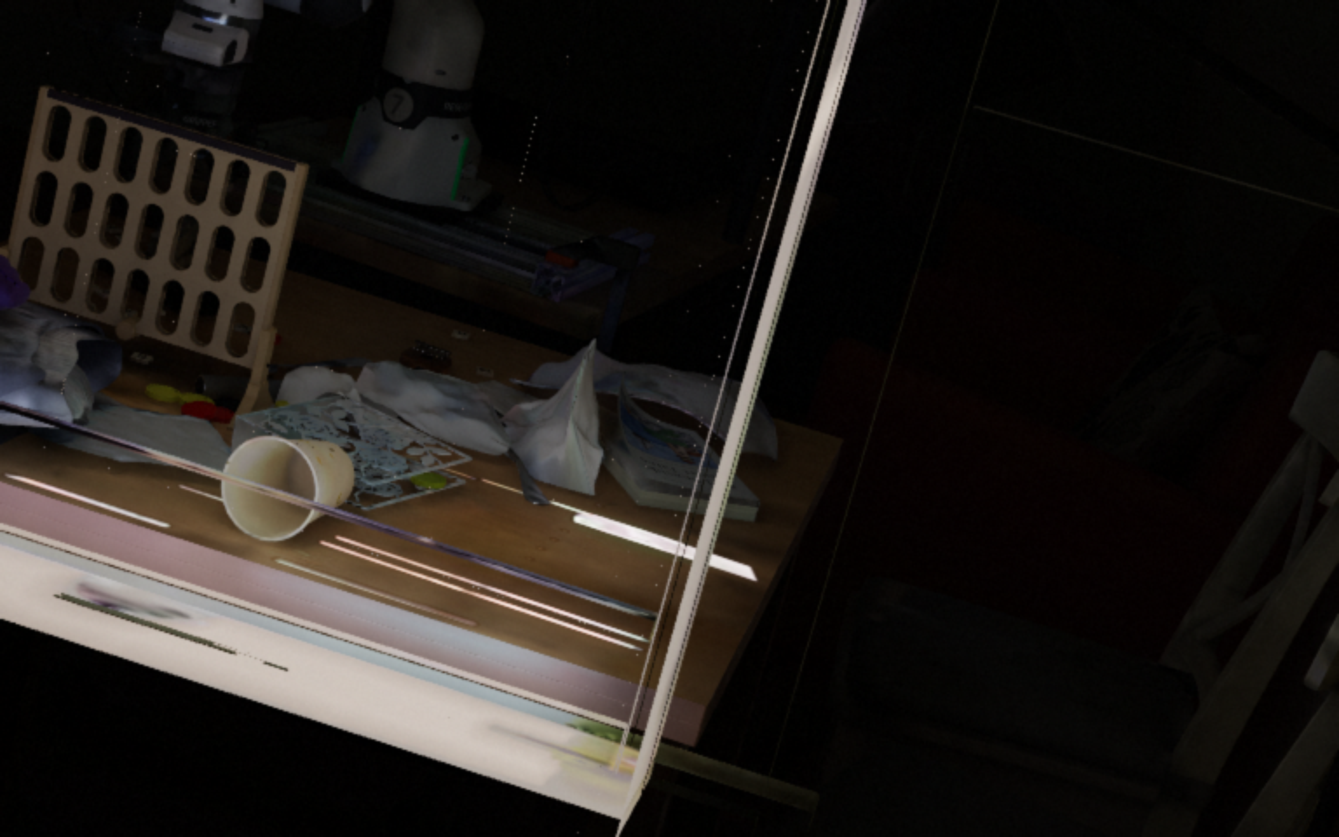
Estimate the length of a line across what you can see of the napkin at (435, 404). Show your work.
Actual size ≈ 14.6 cm
Opposite edges: (357, 380), (503, 426)
Apparent size = √((503 − 357)² + (426 − 380)²) = 153 px
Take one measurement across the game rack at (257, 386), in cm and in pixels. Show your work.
Actual size ≈ 25.9 cm
Opposite edges: (14, 219), (278, 299)
Apparent size = √((278 − 14)² + (299 − 219)²) = 276 px
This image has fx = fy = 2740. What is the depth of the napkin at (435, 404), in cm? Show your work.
Depth = focal length × actual size ÷ apparent size = 2740 × 14.6 ÷ 153 = 261.5 cm
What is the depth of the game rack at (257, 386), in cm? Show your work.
Depth = focal length × actual size ÷ apparent size = 2740 × 25.9 ÷ 276 = 257.1 cm
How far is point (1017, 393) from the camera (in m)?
4.254
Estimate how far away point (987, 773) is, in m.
3.089
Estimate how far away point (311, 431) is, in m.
2.414
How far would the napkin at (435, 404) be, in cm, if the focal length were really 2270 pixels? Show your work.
Depth = focal length × actual size ÷ apparent size = 2270 × 14.6 ÷ 153 = 216.6 cm
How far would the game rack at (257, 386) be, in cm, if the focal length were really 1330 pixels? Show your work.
Depth = focal length × actual size ÷ apparent size = 1330 × 25.9 ÷ 276 = 124.8 cm
